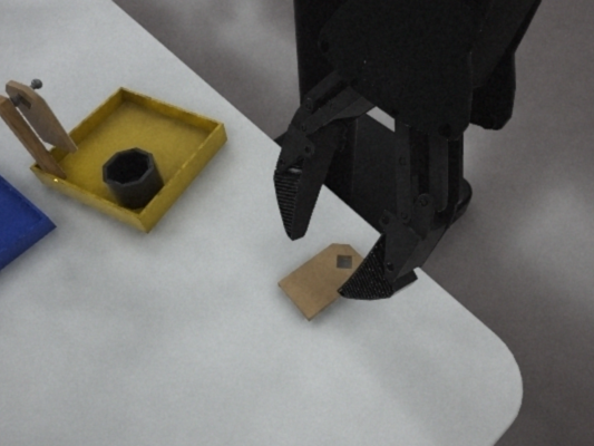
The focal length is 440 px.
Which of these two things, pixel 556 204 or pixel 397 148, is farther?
pixel 556 204

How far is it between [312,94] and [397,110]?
0.211 ft

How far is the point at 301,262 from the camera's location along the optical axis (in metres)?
0.332

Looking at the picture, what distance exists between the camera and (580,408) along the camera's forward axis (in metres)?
0.941

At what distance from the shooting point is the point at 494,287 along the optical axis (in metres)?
1.112

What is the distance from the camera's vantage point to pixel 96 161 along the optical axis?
0.393m

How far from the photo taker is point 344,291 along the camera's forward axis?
27.3 centimetres

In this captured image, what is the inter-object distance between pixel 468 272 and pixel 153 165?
985 millimetres

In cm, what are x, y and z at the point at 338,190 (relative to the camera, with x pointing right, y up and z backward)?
(10.5, 8.4, -111.9)

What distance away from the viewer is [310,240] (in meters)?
0.343

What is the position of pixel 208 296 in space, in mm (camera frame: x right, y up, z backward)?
(-64, -53, -321)

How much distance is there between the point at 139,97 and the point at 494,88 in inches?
12.97

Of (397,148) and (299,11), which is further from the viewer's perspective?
(299,11)

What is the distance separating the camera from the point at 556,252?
1158 mm

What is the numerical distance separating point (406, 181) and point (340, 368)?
0.455ft

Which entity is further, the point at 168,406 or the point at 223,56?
the point at 223,56

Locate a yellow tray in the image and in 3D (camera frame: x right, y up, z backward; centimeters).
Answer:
(110,164), at (-14.8, 4.7, -35.2)

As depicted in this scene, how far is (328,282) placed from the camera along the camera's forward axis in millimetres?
314
